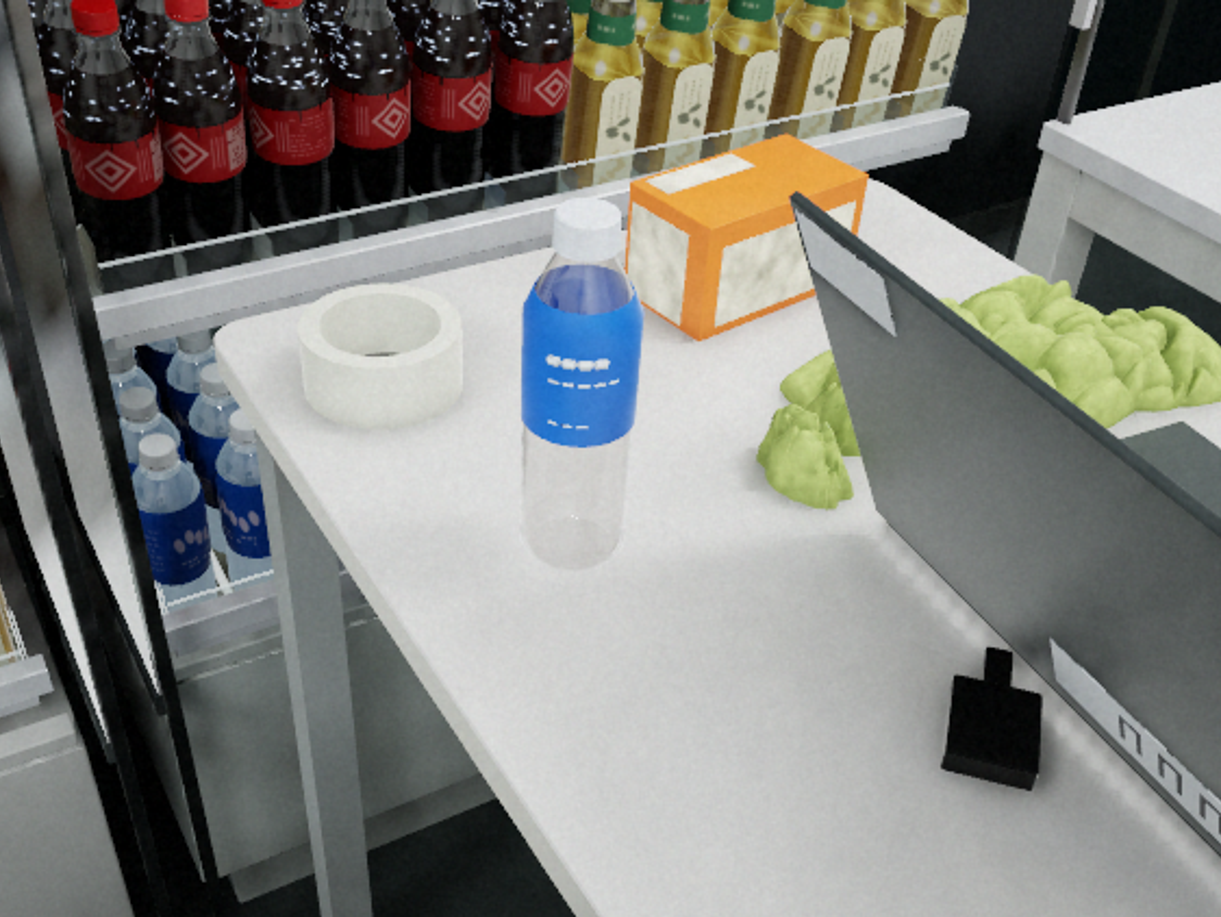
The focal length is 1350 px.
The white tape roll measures 10.3 cm across.
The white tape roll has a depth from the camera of 84.0 cm.
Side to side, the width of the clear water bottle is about 6.0 cm.
